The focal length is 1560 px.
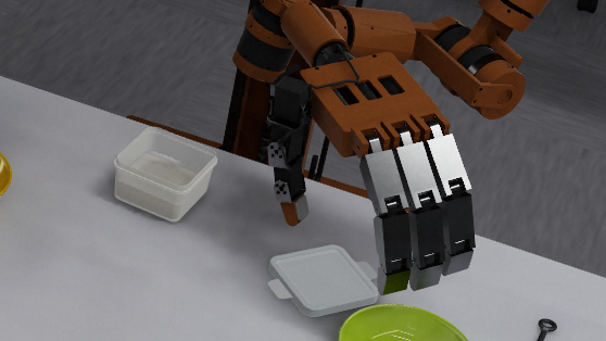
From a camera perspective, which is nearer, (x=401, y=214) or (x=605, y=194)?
(x=401, y=214)

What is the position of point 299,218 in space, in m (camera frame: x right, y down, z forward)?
(-0.004, 0.055, 1.771)

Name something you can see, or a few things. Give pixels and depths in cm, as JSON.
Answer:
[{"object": "square white kitchenware", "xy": [323, 292], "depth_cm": 177.4}, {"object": "plastic container", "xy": [140, 196], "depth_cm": 184.1}]

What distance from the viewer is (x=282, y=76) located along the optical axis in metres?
1.72

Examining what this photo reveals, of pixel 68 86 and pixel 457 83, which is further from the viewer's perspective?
pixel 68 86

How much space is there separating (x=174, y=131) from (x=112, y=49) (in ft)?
2.78

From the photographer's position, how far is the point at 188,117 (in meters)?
3.46

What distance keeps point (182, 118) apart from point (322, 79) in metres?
1.73

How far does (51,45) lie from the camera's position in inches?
141.80

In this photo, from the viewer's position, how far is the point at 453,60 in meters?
2.02

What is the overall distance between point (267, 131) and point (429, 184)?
0.97 m

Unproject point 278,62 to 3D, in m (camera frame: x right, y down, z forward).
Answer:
(-0.030, -0.132, 1.906)

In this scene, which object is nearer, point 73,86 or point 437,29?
point 437,29

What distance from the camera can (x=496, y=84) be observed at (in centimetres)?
199.7

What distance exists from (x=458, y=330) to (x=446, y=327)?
1.5 centimetres

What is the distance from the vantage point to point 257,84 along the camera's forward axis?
2595 millimetres

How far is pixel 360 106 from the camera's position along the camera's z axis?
67.05 inches

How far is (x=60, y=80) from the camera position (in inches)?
137.17
